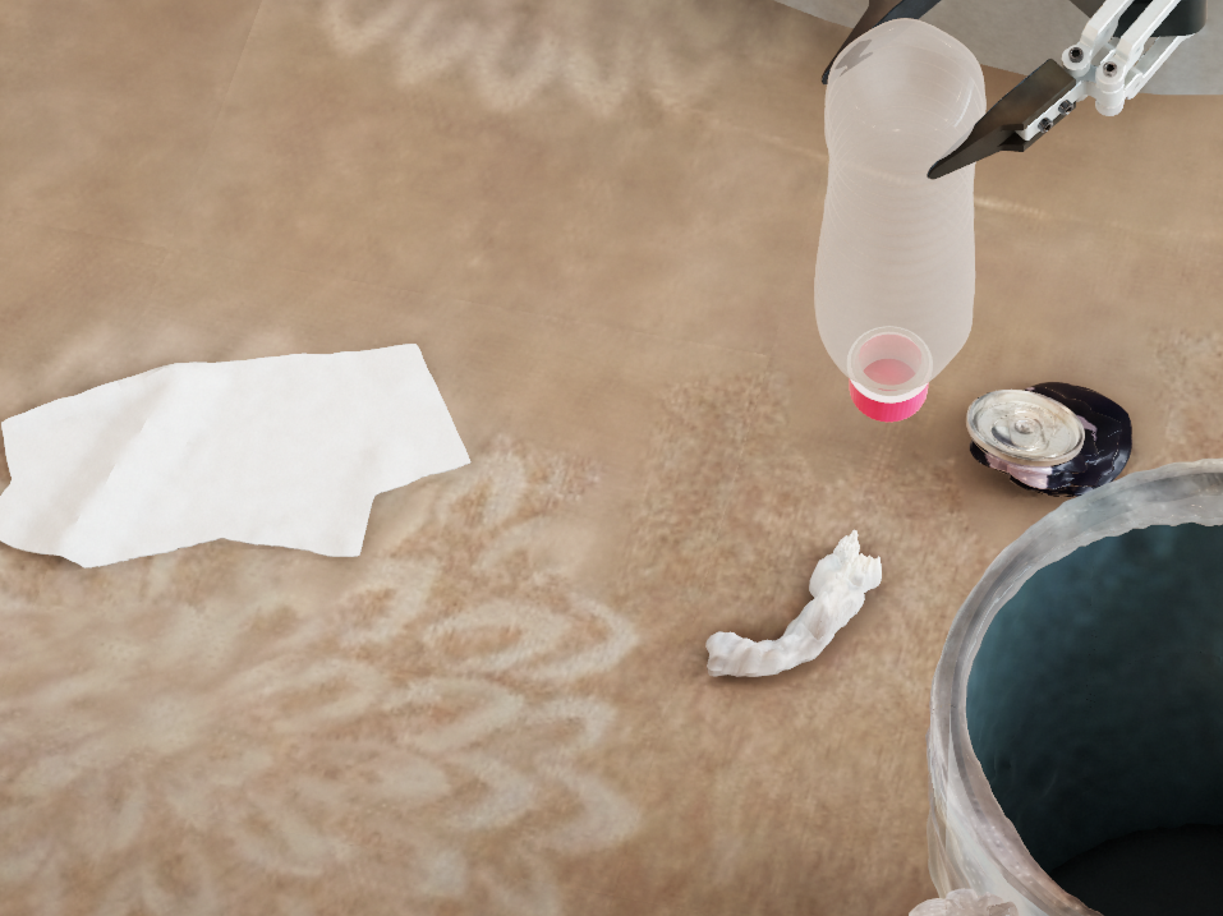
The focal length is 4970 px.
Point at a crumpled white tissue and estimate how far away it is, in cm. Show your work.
Pixel: (730, 650)
Endpoints: (726, 674), (880, 560)
Size in pixels = sqrt((880 - 726)**2 + (674 - 560)**2) = 192 px
True size ~ 8.8 cm
Depth = focal length * true size / size in pixels = 4970 * 8.8 / 192 = 227.8 cm
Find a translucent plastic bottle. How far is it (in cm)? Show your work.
Pixel: (868, 254)
Endpoints: (824, 205), (973, 215)
Size in pixels = sqrt((973 - 824)**2 + (215 - 205)**2) = 149 px
True size ~ 5.4 cm
Depth = focal length * true size / size in pixels = 4970 * 5.4 / 149 = 180.1 cm
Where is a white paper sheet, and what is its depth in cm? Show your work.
Pixel: (208, 435)
Endpoints: (11, 480), (462, 443)
Size in pixels = sqrt((462 - 11)**2 + (480 - 443)**2) = 453 px
True size ~ 21.2 cm
Depth = focal length * true size / size in pixels = 4970 * 21.2 / 453 = 232.6 cm
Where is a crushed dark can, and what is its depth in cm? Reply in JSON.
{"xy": [1044, 454], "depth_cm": 228.3}
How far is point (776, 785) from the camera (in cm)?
223.4
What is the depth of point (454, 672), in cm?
227.0
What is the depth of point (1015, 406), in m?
2.31
